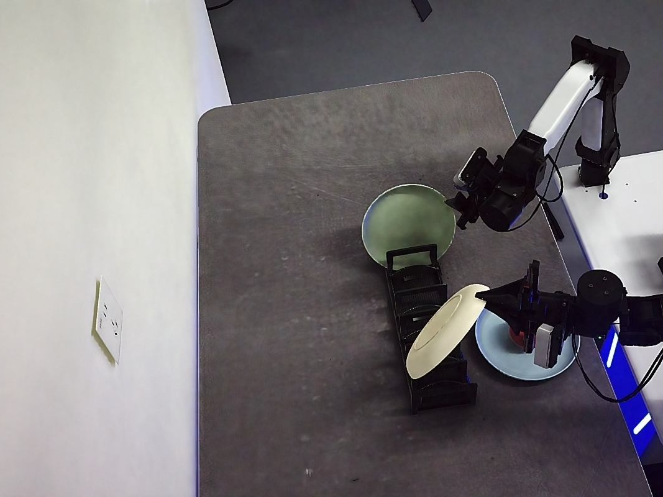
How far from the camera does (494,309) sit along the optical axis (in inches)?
46.60

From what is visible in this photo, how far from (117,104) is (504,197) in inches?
26.02

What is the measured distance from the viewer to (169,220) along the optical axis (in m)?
1.452

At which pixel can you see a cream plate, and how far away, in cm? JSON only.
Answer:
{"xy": [437, 330], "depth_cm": 121.6}

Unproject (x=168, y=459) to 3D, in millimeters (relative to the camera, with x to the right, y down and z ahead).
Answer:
(-259, 335, 1193)

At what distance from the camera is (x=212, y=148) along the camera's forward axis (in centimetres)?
186.0

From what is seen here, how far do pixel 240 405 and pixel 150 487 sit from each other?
1.218ft

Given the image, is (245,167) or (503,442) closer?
(503,442)

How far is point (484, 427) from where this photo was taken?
1.366 m

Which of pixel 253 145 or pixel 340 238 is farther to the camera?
pixel 253 145

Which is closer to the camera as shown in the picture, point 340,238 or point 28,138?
point 28,138

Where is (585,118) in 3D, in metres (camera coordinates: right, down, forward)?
(0.498, -0.255, 1.486)

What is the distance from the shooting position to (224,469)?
53.63 inches

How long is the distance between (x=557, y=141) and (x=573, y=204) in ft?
1.255

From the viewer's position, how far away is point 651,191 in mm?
1657

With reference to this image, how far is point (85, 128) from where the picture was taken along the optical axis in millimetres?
1008

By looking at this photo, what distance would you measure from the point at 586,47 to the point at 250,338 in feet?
2.728

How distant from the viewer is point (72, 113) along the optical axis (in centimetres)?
96.3
